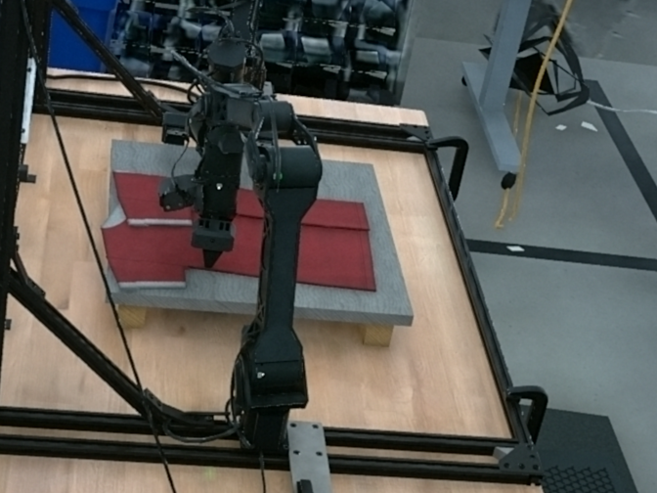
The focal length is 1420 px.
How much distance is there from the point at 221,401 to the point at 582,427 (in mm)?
1669

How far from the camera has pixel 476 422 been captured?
2022 millimetres

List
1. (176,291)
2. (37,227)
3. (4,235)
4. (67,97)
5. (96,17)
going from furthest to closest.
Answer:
(96,17) > (67,97) > (37,227) > (176,291) > (4,235)

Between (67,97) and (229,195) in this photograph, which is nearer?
(229,195)

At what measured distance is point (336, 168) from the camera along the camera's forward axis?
242.3cm

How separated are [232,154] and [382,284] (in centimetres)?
33.2

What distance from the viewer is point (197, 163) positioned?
7.729ft

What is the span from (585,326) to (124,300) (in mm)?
2069

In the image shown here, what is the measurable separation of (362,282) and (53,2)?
778 mm

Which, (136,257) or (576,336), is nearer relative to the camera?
(136,257)

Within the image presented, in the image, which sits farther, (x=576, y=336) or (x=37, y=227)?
(x=576, y=336)

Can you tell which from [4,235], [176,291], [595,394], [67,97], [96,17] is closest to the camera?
[4,235]

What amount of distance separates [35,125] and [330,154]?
0.54m

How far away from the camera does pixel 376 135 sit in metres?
2.71

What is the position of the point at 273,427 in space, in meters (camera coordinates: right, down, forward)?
(-0.071, 0.233, 1.828)

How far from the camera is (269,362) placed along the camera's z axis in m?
1.81

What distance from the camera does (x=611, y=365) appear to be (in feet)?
12.13

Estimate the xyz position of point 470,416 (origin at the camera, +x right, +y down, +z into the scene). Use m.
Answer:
(0.203, 0.242, 2.031)

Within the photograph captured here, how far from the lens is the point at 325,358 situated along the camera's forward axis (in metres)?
2.09

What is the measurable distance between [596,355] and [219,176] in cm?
197.3

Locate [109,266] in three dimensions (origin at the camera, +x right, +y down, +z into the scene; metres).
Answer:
(-0.316, 0.029, 2.054)

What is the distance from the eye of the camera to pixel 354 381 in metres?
2.05

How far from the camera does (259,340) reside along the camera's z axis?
5.885ft
